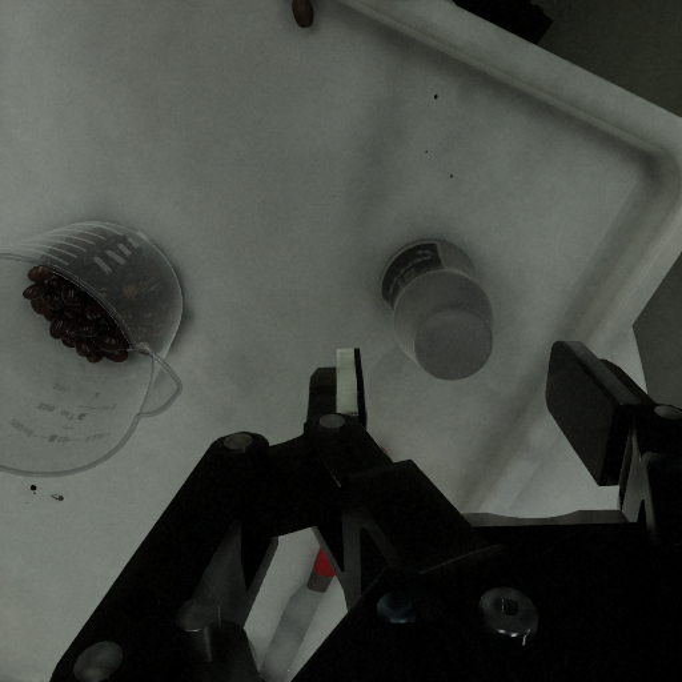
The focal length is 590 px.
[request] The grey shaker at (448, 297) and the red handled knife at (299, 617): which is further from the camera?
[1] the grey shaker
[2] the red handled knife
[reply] [2] the red handled knife
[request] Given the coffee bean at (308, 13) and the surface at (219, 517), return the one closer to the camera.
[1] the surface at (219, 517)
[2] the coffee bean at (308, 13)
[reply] [1] the surface at (219, 517)
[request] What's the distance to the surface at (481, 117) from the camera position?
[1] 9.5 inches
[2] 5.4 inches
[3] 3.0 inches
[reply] [1] 9.5 inches
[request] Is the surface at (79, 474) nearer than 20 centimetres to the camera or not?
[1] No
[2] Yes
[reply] [1] No
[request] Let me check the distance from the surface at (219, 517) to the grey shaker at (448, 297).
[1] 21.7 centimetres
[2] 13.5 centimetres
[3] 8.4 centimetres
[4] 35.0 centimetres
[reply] [2] 13.5 centimetres
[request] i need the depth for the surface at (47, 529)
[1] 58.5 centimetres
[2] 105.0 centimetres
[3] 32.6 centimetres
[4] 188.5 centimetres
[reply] [3] 32.6 centimetres
